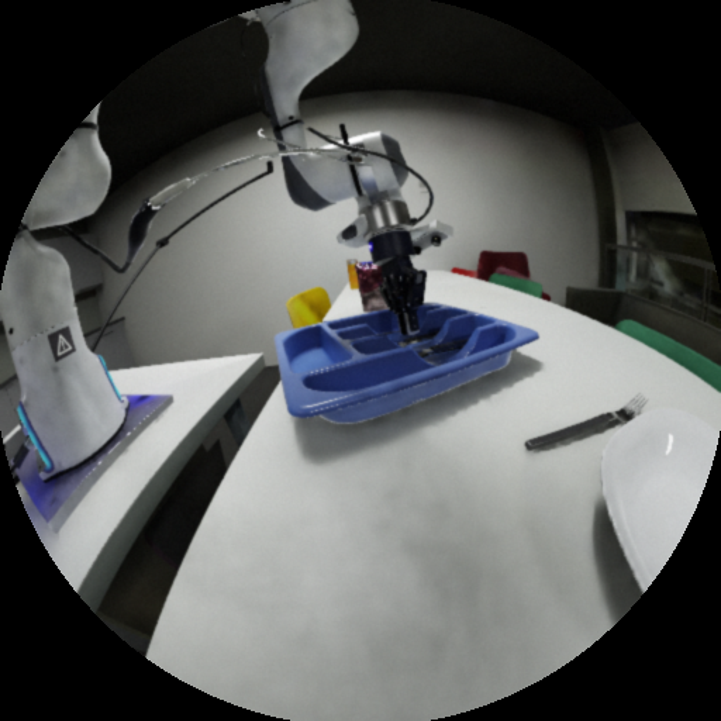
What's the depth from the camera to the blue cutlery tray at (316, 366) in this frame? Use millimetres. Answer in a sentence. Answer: The camera is separated from the blue cutlery tray at (316, 366) by 395 mm.
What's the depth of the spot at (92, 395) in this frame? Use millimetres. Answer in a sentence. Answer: The camera is separated from the spot at (92, 395) by 168 mm.
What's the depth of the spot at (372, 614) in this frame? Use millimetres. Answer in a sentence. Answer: The camera is separated from the spot at (372, 614) by 86 mm.
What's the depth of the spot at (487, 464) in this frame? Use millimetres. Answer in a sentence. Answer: The camera is separated from the spot at (487, 464) by 176 mm.
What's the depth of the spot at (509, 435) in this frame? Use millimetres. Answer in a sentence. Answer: The camera is separated from the spot at (509, 435) by 199 mm.
